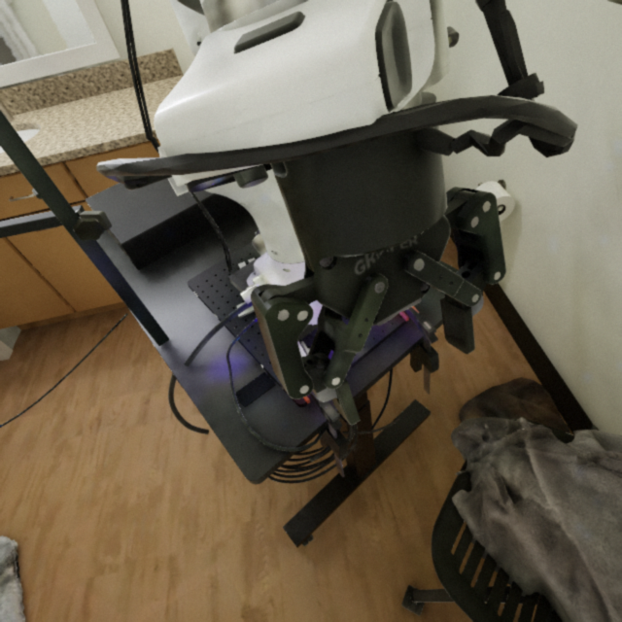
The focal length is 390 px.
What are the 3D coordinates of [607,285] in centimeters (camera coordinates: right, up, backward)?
(76.4, 6.6, -99.9)

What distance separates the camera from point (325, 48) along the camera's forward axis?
3.40 inches

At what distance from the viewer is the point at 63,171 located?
1.42 metres

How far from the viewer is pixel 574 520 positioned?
61.4cm

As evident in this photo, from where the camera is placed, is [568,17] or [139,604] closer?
[568,17]

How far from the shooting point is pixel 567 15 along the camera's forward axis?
939 millimetres

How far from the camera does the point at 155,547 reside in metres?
1.27

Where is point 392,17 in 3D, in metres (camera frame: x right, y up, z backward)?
(0.021, 0.077, -0.102)

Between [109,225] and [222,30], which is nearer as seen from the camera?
[222,30]

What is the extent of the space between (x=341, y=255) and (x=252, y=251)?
2.734 feet

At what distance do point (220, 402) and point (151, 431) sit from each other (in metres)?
1.01

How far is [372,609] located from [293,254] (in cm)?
104.8

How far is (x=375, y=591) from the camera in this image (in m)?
1.10

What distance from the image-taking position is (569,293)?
1161mm

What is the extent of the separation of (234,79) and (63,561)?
1.69 meters

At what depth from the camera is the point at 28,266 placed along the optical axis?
66.81 inches

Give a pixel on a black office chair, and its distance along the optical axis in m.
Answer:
(449,521), 0.763 m

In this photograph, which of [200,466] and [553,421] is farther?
[200,466]
